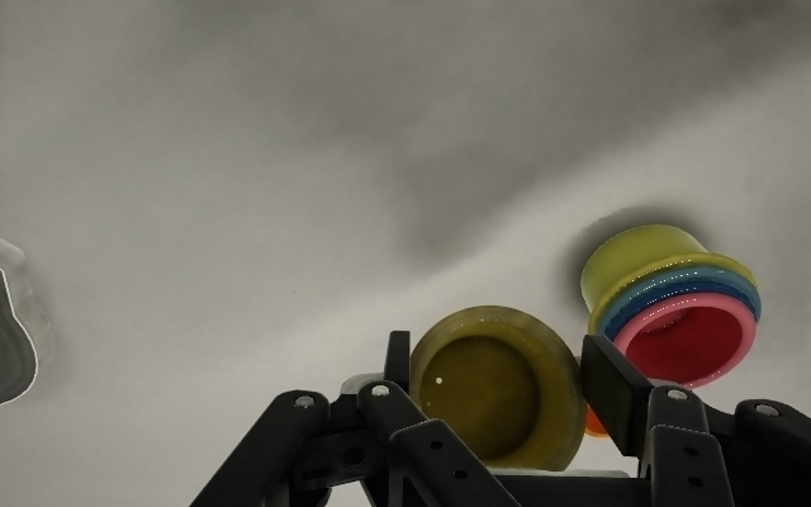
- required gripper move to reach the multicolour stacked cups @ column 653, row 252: 9.6 centimetres to the right, 1.6 centimetres up, 8.1 centimetres forward
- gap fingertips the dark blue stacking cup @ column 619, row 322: 9.8 centimetres
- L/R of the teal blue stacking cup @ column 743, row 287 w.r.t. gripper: right
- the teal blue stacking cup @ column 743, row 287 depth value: 22.3 centimetres
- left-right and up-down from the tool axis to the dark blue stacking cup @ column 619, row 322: 7.4 centimetres to the right, 1.5 centimetres down
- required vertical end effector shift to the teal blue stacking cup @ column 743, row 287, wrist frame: 0.5 centimetres up
